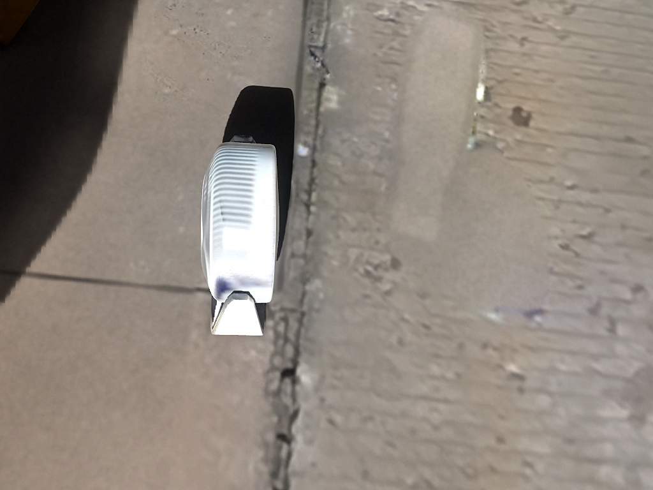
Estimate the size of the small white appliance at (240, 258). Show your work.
Physical span ≈ 21.8 cm
Edges: (240, 135), (240, 334)
Span in the image = 334 - 135 = 199 px
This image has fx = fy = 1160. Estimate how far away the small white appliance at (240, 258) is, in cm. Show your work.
Depth = focal length × physical span / span in the image = 1160 × 21.8 / 199 = 127.1 cm
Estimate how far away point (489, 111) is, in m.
1.47
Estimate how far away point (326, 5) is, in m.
1.50
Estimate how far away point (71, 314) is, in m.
1.31
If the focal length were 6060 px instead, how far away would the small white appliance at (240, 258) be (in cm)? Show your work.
Depth = focal length × physical span / span in the image = 6060 × 21.8 / 199 = 663.9 cm
